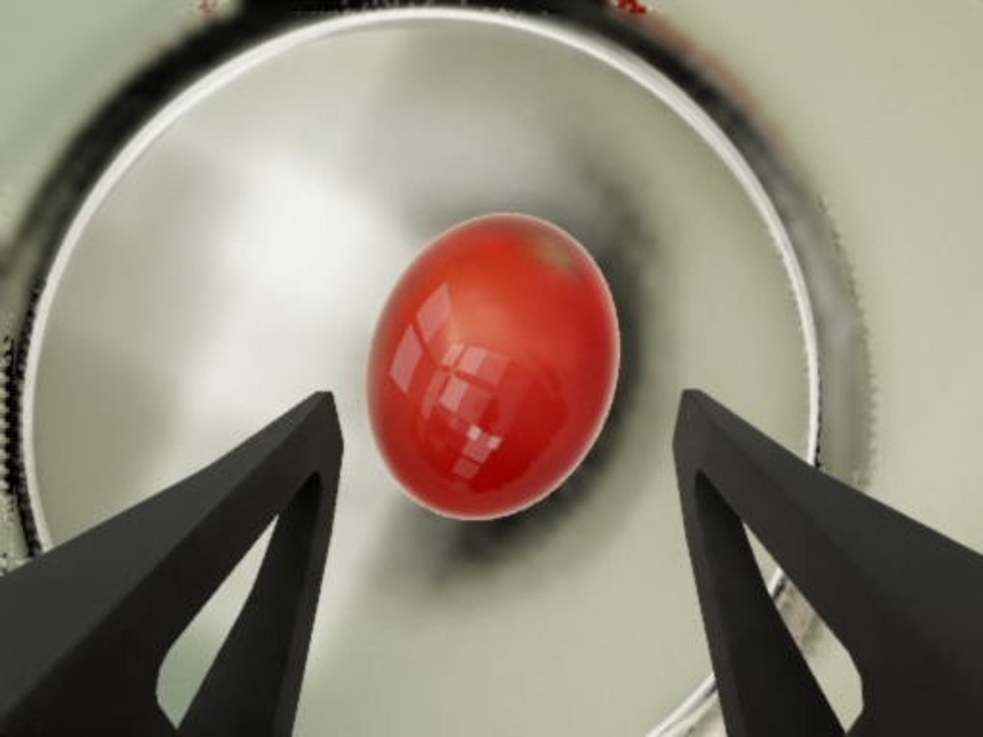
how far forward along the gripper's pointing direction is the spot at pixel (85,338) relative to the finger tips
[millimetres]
45 millimeters from the fingertips.
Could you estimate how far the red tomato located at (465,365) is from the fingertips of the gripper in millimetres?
The gap is 16 millimeters.
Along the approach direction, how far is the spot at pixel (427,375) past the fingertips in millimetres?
Something like 13 millimeters.
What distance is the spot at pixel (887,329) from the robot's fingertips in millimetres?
About 114 millimeters from the spot at pixel (887,329).
